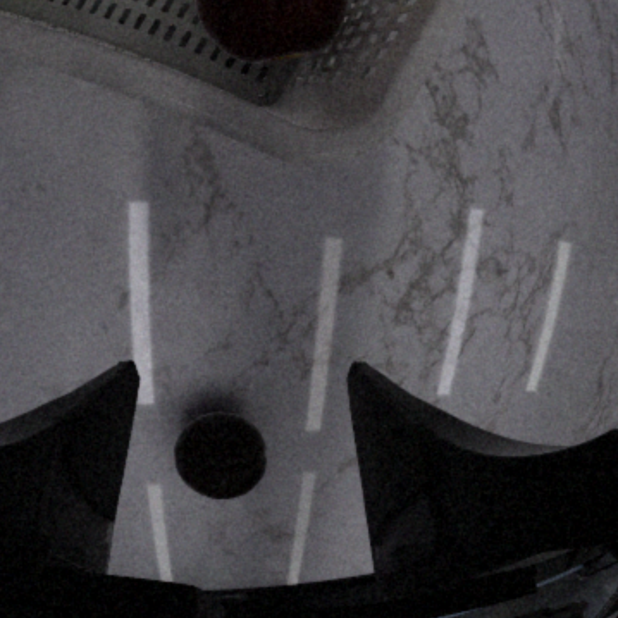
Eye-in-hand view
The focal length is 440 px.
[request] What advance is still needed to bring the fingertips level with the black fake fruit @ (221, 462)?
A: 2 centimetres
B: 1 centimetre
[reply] B: 1 centimetre
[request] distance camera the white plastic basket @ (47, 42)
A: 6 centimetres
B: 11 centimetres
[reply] B: 11 centimetres
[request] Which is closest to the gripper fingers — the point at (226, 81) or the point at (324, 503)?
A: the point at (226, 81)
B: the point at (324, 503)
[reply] A: the point at (226, 81)
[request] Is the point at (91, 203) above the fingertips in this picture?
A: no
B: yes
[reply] B: yes
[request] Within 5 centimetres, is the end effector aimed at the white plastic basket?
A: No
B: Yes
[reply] A: No
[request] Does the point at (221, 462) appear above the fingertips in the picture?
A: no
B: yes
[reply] A: no
